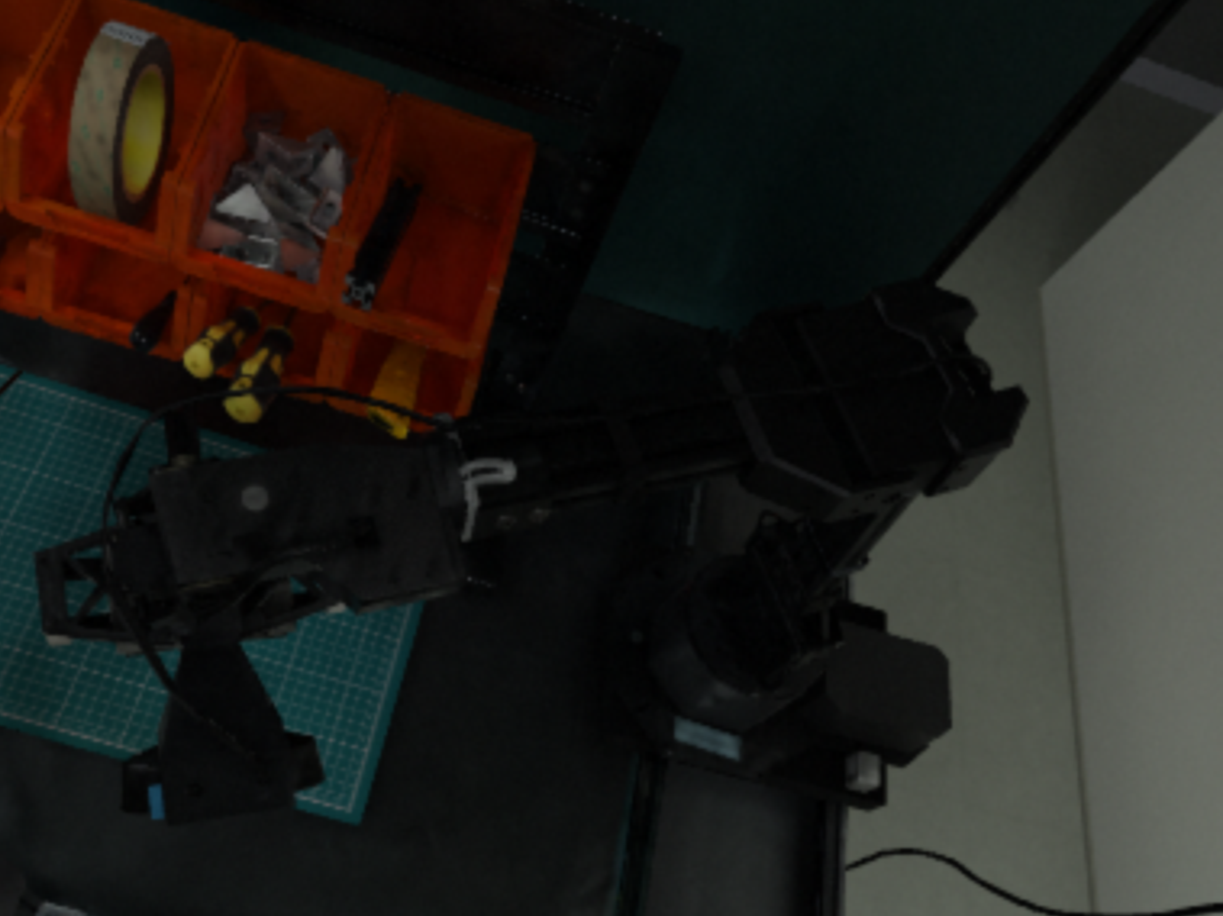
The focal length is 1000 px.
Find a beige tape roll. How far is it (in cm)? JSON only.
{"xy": [143, 88], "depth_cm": 65.8}
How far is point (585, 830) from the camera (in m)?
0.814
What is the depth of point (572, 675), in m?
0.873
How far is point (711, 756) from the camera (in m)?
0.820
